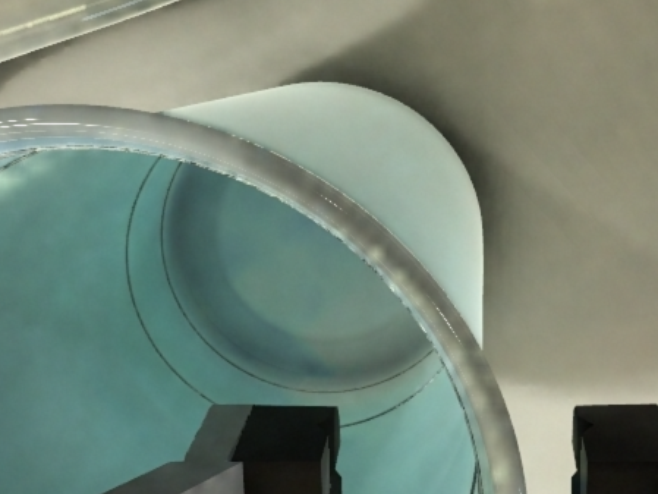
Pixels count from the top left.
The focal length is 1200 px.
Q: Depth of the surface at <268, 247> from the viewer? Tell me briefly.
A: Looks like 24.3 centimeters.
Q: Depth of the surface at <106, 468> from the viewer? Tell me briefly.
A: Looks like 20.7 centimeters.
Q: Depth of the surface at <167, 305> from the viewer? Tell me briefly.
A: Looks like 24.3 centimeters.
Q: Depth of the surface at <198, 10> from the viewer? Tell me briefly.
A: Looks like 23.7 centimeters.
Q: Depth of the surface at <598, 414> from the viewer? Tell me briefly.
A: Looks like 13.4 centimeters.
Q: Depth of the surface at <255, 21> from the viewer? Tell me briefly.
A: Looks like 23.5 centimeters.
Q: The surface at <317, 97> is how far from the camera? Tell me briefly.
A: 19.9 centimeters from the camera.
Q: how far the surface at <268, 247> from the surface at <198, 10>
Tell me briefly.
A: Around 4.8 centimeters, point to point.
